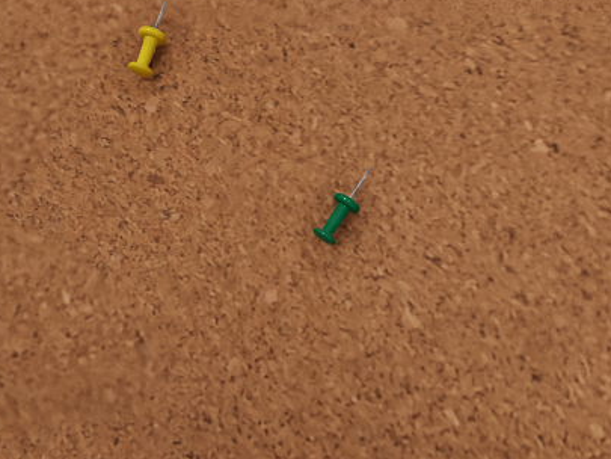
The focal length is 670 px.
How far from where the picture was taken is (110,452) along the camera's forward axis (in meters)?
0.164

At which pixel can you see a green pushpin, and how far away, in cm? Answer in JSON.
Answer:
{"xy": [334, 224], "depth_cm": 17.5}

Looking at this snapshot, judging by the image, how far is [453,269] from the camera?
17.8 centimetres

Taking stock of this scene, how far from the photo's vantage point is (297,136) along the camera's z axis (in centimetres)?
18.6

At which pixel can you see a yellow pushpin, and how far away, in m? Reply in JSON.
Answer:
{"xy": [147, 50], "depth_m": 0.186}

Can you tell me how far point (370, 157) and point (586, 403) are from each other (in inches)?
3.33

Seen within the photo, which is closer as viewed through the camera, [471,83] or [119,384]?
[119,384]

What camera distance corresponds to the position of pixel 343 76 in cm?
19.1

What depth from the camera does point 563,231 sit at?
0.595 feet

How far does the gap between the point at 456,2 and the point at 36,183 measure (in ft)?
0.429

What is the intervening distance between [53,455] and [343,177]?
99mm

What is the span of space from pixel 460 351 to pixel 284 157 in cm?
6.9

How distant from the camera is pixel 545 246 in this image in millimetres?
180

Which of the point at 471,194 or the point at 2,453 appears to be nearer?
the point at 2,453

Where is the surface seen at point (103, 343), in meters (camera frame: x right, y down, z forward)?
(-0.050, 0.028, 0.170)

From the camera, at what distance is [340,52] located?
7.62 inches

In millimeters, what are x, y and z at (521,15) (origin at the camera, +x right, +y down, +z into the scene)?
(65, -64, 199)

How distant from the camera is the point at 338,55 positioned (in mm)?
193
